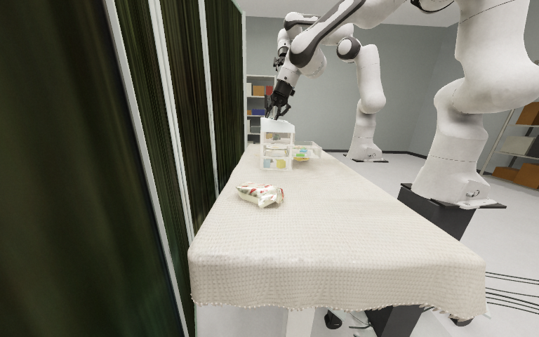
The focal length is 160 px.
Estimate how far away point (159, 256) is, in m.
0.352
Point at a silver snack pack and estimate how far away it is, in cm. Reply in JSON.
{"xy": [264, 194], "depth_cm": 46.1}
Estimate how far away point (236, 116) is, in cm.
158.1
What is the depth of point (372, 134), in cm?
95.1
